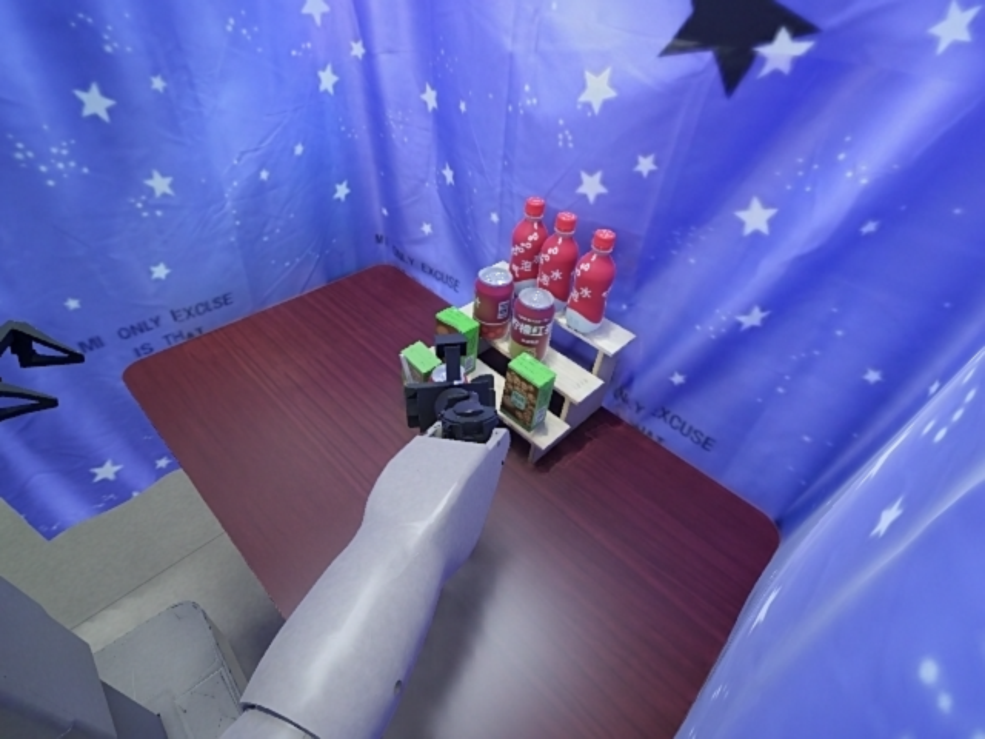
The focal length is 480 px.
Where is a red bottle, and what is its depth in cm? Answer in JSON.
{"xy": [601, 276], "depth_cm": 68.8}
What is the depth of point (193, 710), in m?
0.912
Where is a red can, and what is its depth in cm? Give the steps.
Location: (530, 316)
Edges: (511, 320), (552, 326)
Size in the image = sqrt((552 - 511)^2 + (326 - 320)^2) = 41 px
Physical size ≈ 6.5 cm
Depth = focal length * physical size / size in the image = 480 * 6.5 / 41 = 76.1 cm
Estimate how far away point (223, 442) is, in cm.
76.8
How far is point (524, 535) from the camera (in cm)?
69.4
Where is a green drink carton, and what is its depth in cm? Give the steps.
Location: (524, 384)
Edges: (503, 386), (550, 398)
Size in the image = sqrt((550 - 503)^2 + (398 - 386)^2) = 49 px
Physical size ≈ 7.5 cm
Depth = focal length * physical size / size in the image = 480 * 7.5 / 49 = 73.5 cm
